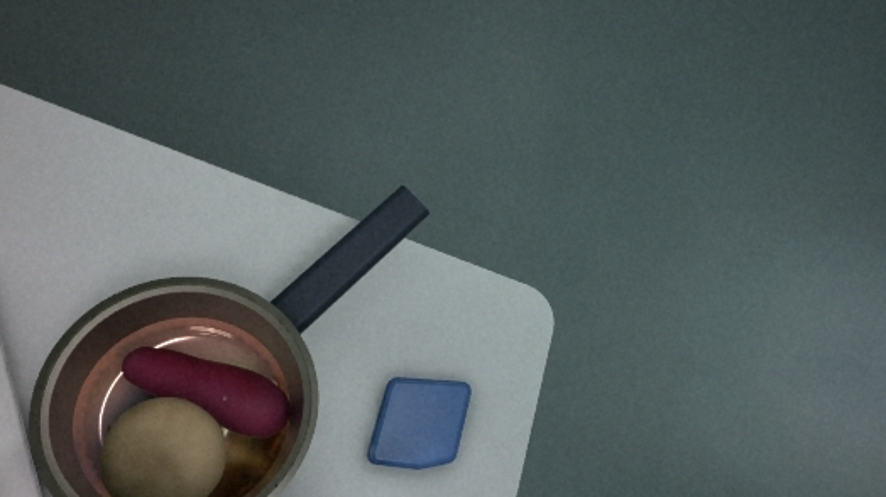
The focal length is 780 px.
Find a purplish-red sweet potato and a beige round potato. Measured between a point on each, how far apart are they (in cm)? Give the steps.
Purplish-red sweet potato: at (188, 377), depth ≈ 52.9 cm
Beige round potato: at (169, 445), depth ≈ 49.4 cm
Difference in the image plane ≈ 3.6 cm
Depth difference = 52.9 - 49.4 = 3.5 cm
Straight-line distance = sqrt(difference in the image plane^2 + depth difference^2) = sqrt(3.6^2 + 3.5^2) = 5.0 cm
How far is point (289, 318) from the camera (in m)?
0.527
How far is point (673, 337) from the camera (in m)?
1.600
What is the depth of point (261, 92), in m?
1.444
